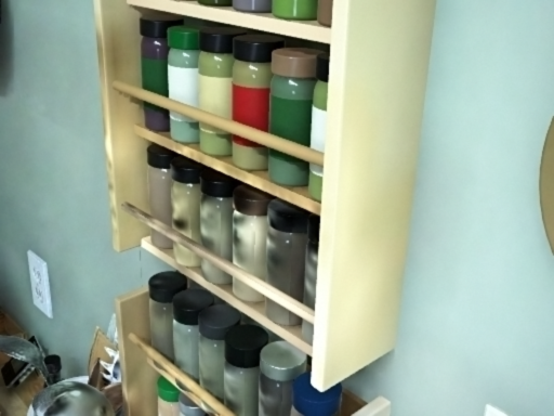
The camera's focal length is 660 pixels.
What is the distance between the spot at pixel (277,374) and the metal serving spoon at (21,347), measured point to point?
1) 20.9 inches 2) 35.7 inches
1
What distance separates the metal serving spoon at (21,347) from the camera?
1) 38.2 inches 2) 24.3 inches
1
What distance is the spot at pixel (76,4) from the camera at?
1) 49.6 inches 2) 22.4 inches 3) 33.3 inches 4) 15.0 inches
3
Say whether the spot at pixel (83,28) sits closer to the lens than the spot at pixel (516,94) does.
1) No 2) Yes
1
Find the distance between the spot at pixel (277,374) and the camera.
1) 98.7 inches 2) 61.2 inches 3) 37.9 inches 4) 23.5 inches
4
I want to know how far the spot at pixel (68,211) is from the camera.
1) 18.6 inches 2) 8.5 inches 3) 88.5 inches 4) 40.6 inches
4
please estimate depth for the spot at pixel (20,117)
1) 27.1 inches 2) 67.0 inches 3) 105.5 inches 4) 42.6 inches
4
